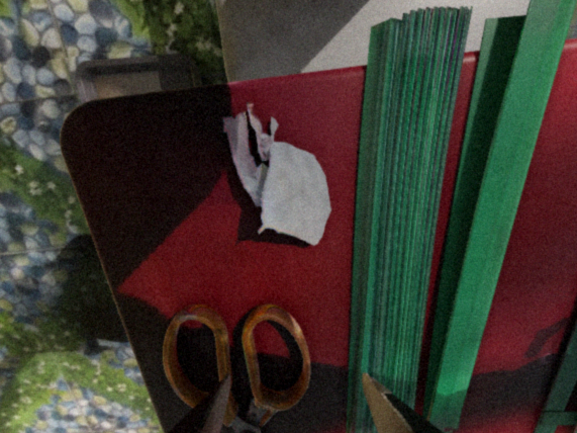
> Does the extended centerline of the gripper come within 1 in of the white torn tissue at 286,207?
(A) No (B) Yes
(A) No
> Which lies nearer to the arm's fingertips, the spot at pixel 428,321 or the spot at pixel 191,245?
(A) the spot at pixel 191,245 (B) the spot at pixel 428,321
(A) the spot at pixel 191,245
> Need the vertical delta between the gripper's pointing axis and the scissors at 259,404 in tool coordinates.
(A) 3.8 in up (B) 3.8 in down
(B) 3.8 in down
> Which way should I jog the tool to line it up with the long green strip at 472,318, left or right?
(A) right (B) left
(A) right
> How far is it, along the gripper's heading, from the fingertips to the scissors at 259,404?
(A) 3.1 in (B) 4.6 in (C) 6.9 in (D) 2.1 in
(B) 4.6 in
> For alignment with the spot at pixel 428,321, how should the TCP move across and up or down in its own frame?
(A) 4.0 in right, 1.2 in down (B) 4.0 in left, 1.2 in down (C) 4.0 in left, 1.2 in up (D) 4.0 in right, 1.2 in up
(A) 4.0 in right, 1.2 in down
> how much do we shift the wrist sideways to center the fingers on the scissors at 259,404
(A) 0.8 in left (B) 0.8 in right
(A) 0.8 in left
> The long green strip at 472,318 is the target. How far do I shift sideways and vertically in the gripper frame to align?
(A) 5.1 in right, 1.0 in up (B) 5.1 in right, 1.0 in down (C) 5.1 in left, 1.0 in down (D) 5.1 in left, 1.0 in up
(B) 5.1 in right, 1.0 in down
